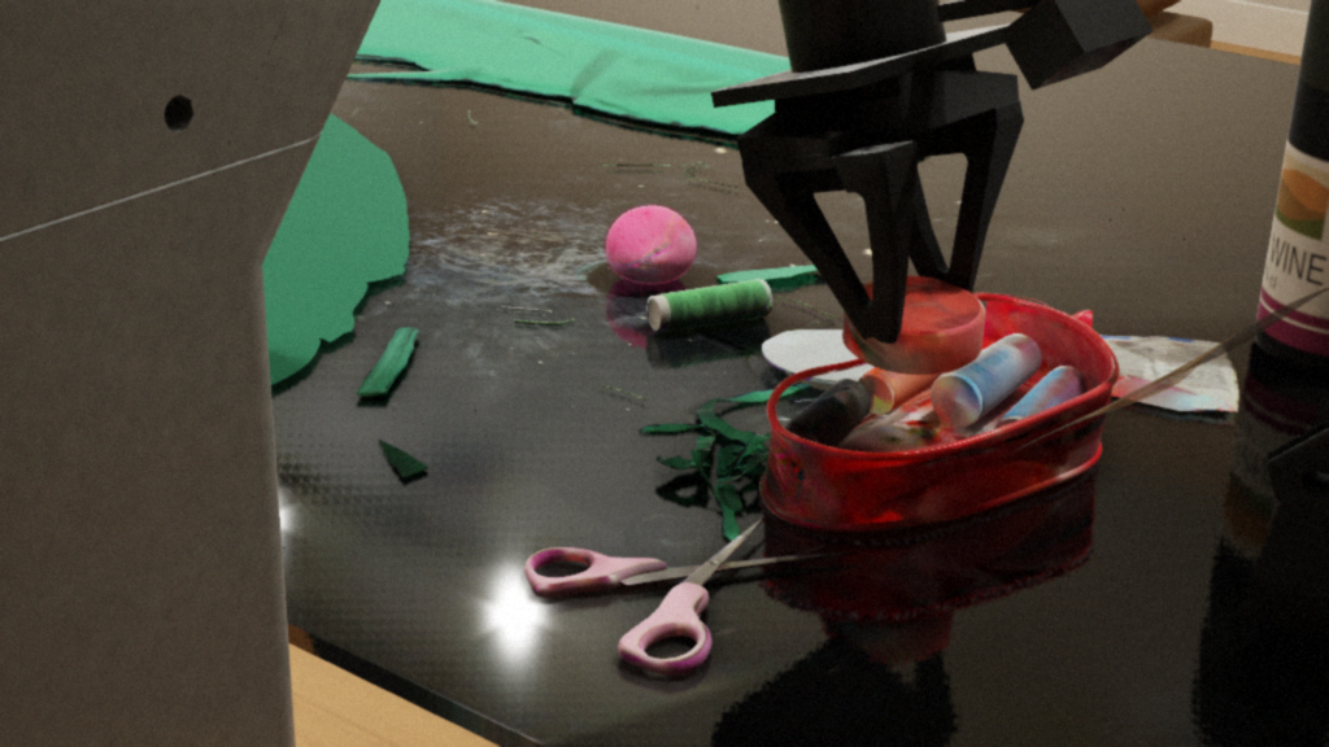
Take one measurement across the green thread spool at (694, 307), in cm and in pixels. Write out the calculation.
Physical size ≈ 5.8 cm
Opposite edges: (647, 315), (772, 296)
Apparent size = √((772 - 647)² + (315 - 296)²) = 126 px
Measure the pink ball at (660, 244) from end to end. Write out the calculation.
Physical size ≈ 4.5 cm
Opposite edges: (603, 244), (697, 244)
Apparent size = 697 - 603 = 94 px
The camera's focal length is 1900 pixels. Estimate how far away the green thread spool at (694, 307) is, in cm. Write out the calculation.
Distance from the camera = focal length × physical size / apparent size = 1900 × 5.8 / 126 = 87.5 cm
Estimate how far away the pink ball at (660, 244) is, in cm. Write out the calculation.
Distance from the camera = focal length × physical size / apparent size = 1900 × 4.5 / 94 = 91.0 cm
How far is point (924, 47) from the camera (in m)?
0.67
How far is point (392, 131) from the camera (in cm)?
110.8
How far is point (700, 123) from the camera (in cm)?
111.8
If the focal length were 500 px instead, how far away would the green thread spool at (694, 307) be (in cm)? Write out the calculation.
Distance from the camera = focal length × physical size / apparent size = 500 × 5.8 / 126 = 23.0 cm
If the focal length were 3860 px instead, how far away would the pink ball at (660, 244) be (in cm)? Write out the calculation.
Distance from the camera = focal length × physical size / apparent size = 3860 × 4.5 / 94 = 184.8 cm
